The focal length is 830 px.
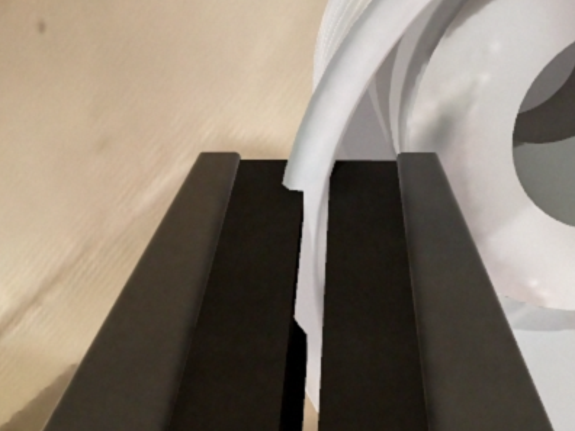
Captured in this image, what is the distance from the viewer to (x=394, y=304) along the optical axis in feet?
0.226

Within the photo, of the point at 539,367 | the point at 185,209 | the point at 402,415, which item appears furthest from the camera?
the point at 539,367

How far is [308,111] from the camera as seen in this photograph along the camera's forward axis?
8.4cm

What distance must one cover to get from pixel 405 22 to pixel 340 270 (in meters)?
0.025

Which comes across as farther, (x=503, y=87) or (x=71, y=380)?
(x=503, y=87)

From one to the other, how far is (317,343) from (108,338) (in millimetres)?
36

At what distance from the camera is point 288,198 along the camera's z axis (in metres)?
0.085

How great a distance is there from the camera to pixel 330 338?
65 millimetres

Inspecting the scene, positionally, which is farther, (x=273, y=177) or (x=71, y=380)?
(x=273, y=177)

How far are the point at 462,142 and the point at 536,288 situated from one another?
0.081ft

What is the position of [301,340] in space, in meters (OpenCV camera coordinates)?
(0.002, 0.014, 0.093)

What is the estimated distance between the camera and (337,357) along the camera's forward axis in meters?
0.063

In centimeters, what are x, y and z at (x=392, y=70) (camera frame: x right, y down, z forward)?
(1.4, -1.9, 10.6)

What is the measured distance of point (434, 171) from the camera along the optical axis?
3.43 inches

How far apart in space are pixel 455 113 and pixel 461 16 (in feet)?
0.038

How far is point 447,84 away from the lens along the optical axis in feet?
0.306

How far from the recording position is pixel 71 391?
2.37 inches

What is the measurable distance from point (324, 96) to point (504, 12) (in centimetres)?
2.4

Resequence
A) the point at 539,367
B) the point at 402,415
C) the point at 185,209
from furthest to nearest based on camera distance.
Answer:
the point at 539,367 > the point at 185,209 > the point at 402,415

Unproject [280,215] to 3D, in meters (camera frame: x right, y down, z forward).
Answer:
(-0.001, 0.000, 0.082)

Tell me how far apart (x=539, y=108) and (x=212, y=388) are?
11.1cm

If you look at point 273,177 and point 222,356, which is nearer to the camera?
point 222,356

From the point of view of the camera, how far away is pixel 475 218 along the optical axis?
102 millimetres
